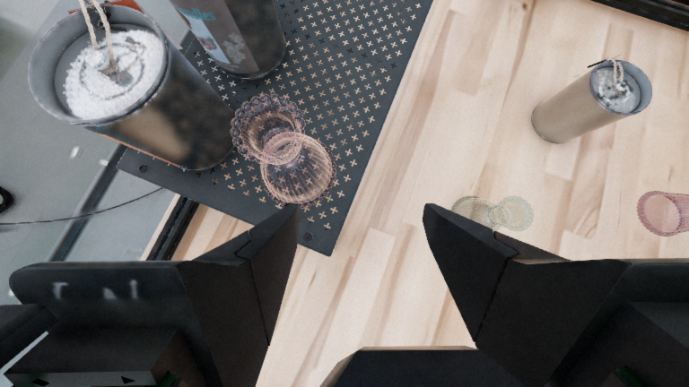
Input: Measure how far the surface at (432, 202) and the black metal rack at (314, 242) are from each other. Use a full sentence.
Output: The actual distance between the surface at (432, 202) and the black metal rack at (314, 242) is close to 0.221 m.
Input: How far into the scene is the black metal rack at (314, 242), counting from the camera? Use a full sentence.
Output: The black metal rack at (314, 242) appears at a camera distance of 0.200 m.
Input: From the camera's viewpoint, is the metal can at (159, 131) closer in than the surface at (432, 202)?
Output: Yes.
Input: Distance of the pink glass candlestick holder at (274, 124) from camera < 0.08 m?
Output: No.
